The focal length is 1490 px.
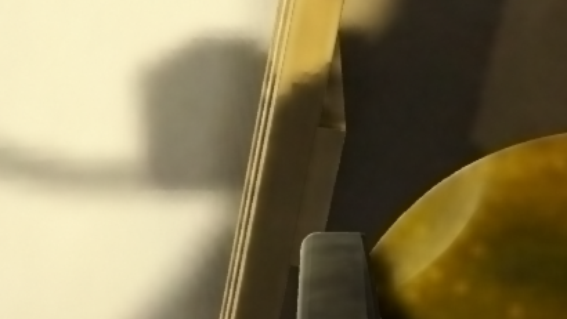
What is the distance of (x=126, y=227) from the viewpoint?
344mm

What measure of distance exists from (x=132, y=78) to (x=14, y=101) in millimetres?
27

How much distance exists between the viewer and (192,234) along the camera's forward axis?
0.344 m

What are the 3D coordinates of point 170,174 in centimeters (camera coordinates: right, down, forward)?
(-2.5, 0.3, 33.7)

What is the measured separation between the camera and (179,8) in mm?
319

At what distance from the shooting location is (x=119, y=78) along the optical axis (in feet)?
1.071

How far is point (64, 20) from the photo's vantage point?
320 millimetres

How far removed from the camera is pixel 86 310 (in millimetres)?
354

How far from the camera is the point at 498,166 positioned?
0.152 metres

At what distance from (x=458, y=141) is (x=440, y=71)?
1.8 centimetres

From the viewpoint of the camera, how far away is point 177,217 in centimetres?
34.2

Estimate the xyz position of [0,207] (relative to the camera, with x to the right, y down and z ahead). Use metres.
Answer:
(-0.064, 0.011, 0.341)

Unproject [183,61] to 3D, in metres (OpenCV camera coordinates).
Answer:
(-0.022, -0.021, 0.325)

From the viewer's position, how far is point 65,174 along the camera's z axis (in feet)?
1.107
